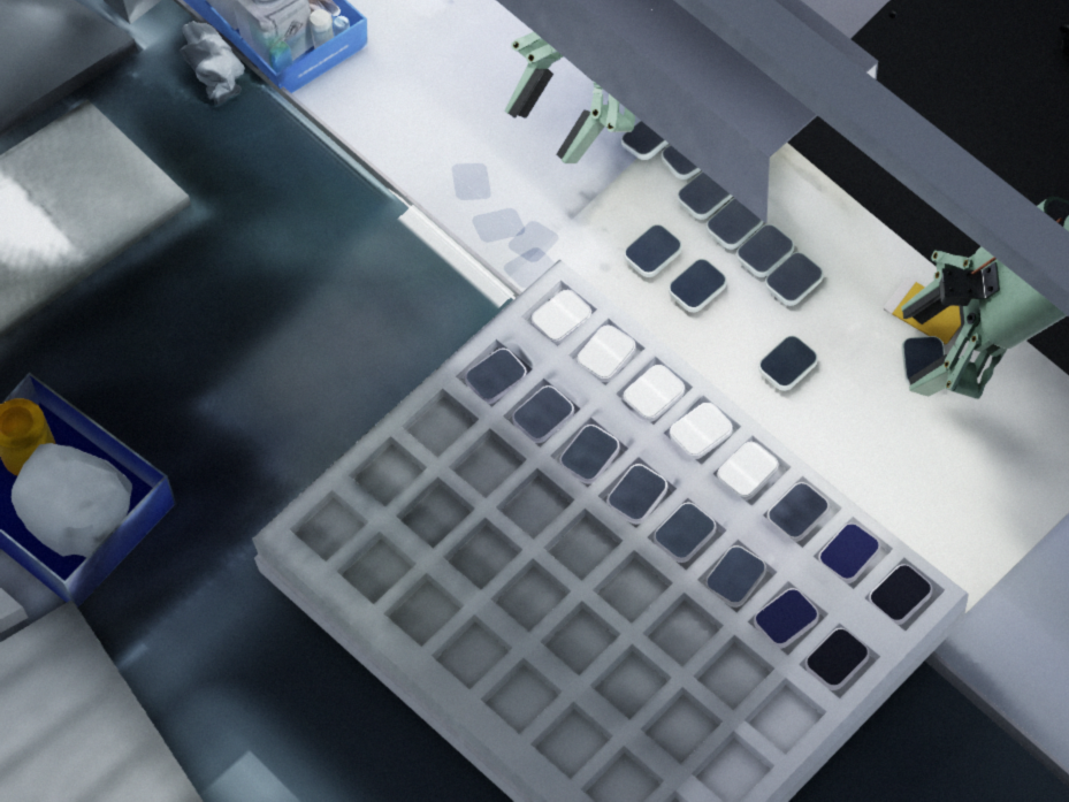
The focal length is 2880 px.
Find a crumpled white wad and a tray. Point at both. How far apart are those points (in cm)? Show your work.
Crumpled white wad: at (212, 61), depth ≈ 265.4 cm
Tray: at (595, 681), depth ≈ 231.3 cm
Offset across the image ≈ 64.0 cm
Depth offset = 265.4 − 231.3 = 34.1 cm
Straight-line distance = √(offset across the image² + depth offset²) = √(64.0² + 34.1²) = 72.5 cm
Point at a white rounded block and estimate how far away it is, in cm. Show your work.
Pixel: (697, 442)
Opposite edges: (680, 446), (723, 414)
Apparent size = √((723 − 680)² + (446 − 414)²) = 54 px
Real size ≈ 4.7 cm
Distance = focal length × real size / apparent size = 2880 × 4.7 / 54 = 250.7 cm
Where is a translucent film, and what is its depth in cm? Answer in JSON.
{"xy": [533, 233], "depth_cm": 259.4}
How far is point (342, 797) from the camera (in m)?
2.344
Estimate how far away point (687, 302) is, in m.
2.558
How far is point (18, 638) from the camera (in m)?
2.395
